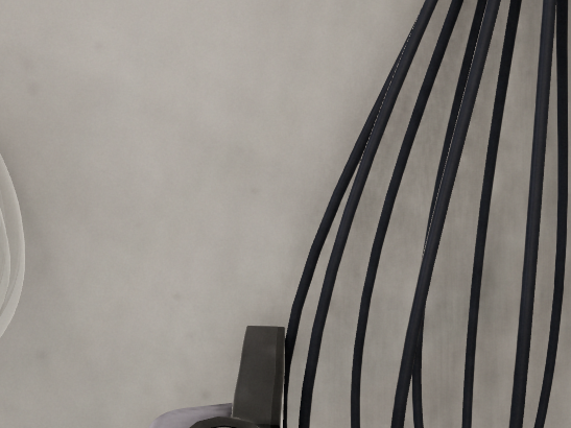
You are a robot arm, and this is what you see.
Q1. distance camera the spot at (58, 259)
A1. about 185 millimetres

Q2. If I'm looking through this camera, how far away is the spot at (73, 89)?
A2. about 175 millimetres

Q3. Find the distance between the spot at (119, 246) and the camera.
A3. about 184 millimetres

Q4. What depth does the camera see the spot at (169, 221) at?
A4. about 182 millimetres

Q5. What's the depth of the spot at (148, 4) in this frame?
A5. about 169 millimetres

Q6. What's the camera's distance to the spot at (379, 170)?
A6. about 178 millimetres

